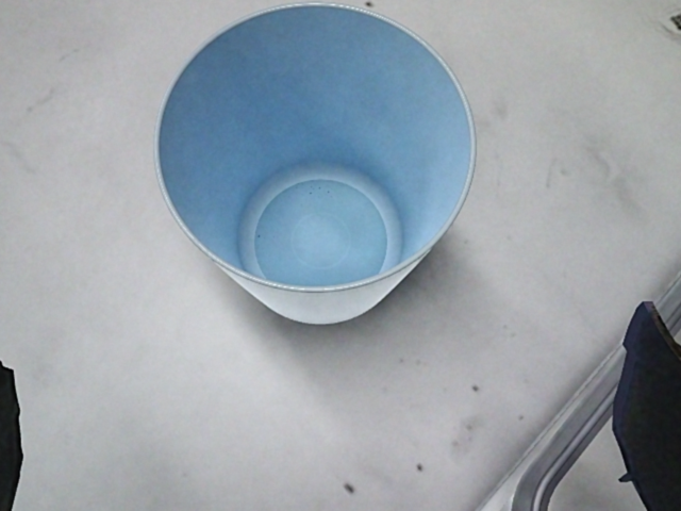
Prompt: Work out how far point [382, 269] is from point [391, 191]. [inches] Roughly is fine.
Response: 1 in

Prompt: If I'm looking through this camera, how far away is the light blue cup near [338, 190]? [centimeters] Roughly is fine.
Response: 26 cm

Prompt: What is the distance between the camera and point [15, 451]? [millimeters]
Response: 128 mm

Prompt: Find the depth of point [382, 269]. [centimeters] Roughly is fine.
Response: 25 cm

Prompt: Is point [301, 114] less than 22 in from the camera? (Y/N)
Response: Y

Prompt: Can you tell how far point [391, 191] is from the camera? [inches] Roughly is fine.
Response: 10 in

